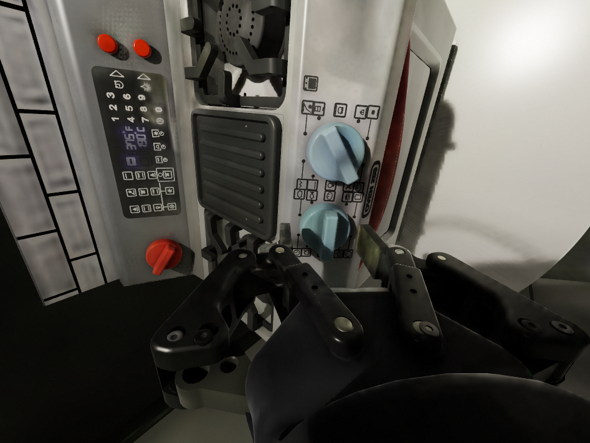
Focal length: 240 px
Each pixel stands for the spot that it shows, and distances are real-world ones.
pixel x=468, y=342 to pixel x=408, y=212 straight line: 0.45 meters
pixel x=213, y=299 to pixel x=232, y=398 straight line: 0.03 meters
pixel x=498, y=131 to pixel x=415, y=137 straight line: 0.13 meters
pixel x=468, y=342 observed depth: 0.08 meters
lens-to-pixel x=120, y=23 distance: 0.21 meters
pixel x=415, y=137 depth from viewpoint: 0.36 meters
depth at pixel x=408, y=212: 0.48 meters
pixel x=232, y=398 z distance from camera: 0.07 meters
